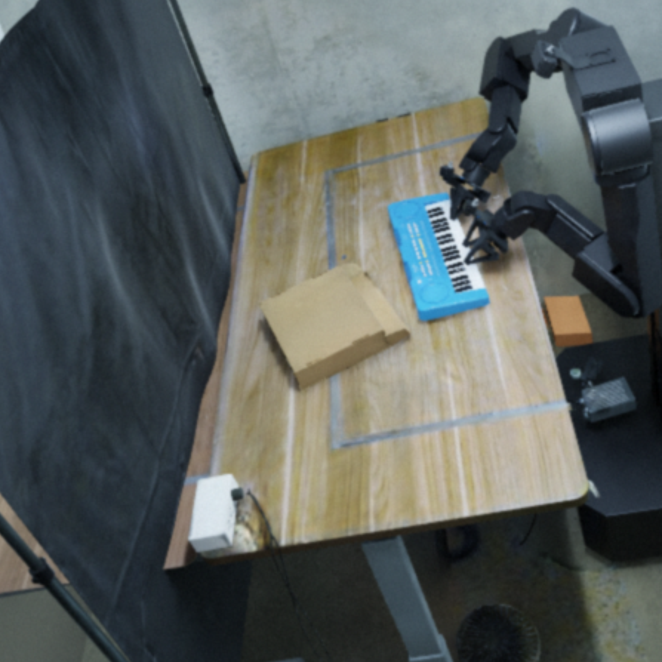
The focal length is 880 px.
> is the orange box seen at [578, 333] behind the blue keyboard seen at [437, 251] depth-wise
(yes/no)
yes
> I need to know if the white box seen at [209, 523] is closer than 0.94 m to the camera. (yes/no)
no
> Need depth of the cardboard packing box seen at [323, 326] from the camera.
about 1.97 m
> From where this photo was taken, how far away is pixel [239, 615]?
about 2.11 m
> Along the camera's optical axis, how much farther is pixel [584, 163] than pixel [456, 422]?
about 1.05 m
